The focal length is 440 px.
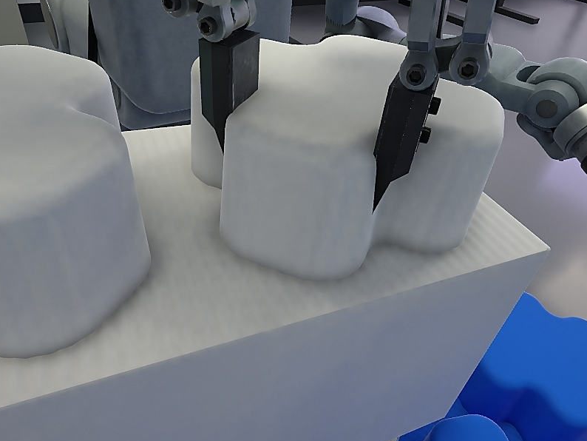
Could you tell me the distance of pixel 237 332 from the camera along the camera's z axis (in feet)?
0.469

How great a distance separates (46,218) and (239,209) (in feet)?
0.209

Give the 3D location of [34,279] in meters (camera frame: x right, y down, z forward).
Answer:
(-0.068, 0.015, 0.115)

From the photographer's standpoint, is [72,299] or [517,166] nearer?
[72,299]

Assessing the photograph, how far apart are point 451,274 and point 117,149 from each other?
130mm

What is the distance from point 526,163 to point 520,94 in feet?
2.882

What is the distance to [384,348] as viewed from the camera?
18.6 centimetres

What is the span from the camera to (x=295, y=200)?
14.5cm

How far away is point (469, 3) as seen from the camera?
3.94 inches

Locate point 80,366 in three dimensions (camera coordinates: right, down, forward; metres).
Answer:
(-0.062, 0.043, 0.128)

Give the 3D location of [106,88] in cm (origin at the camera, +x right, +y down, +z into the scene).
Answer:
(-7.1, -5.0, 16.7)

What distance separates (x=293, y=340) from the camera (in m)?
0.154

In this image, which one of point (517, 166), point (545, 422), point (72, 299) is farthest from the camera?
point (517, 166)

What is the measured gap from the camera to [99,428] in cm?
14.1

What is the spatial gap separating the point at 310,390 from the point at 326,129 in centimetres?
10.9

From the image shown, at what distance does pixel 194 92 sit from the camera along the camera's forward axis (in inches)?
7.37

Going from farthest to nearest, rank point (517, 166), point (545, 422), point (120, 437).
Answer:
point (517, 166), point (545, 422), point (120, 437)

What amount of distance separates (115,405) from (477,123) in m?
0.157

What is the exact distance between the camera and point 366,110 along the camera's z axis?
160 millimetres

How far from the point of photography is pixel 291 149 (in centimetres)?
13.8

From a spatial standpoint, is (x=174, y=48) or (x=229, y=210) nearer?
(x=229, y=210)

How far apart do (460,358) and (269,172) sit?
0.157 meters
